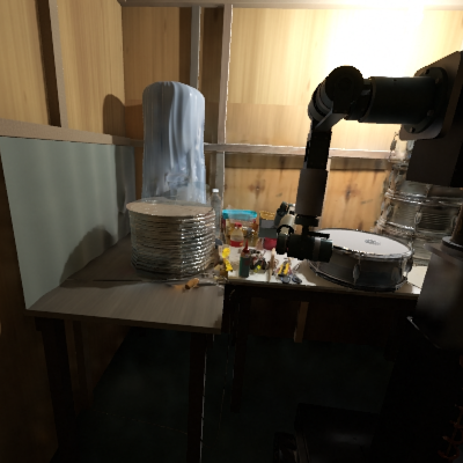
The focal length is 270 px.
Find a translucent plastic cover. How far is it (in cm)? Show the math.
Pixel: (171, 116)
Edge pixels: (143, 140), (203, 140)
Size in pixels = 203 - 143 = 60 px
True size ~ 30.9 cm
Distance = focal length * true size / size in pixels = 270 * 30.9 / 60 = 139.1 cm
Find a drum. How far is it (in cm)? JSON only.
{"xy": [358, 259], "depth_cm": 100.2}
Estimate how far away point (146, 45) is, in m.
1.481
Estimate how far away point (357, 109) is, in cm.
57.1
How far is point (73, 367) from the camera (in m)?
1.224
